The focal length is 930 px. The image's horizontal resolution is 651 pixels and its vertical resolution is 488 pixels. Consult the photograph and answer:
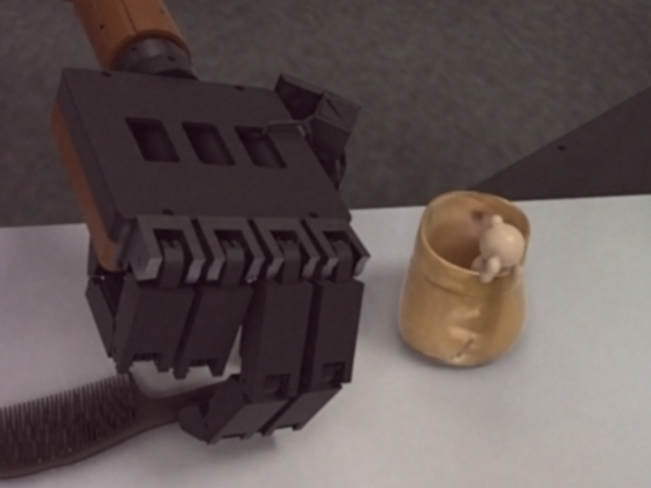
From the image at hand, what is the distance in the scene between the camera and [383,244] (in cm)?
65.2

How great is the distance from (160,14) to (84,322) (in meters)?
0.194

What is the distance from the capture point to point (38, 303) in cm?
59.0

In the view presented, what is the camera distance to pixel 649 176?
110.5 cm

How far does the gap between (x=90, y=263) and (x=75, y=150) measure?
0.057 meters

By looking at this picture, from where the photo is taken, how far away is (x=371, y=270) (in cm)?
63.2

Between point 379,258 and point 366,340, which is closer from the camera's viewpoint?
point 366,340

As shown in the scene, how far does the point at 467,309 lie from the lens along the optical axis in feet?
1.791

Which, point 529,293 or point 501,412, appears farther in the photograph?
point 529,293

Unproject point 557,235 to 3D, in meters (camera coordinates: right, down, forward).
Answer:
(0.169, -0.006, 0.672)

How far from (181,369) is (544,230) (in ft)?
1.092

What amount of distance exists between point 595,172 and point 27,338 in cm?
74.7

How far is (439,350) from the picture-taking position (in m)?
0.565

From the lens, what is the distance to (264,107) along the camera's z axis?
0.526 m

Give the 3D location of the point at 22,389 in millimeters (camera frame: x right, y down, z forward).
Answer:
(-176, 84, 542)

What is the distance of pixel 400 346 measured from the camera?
585 millimetres

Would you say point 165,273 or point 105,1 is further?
point 105,1
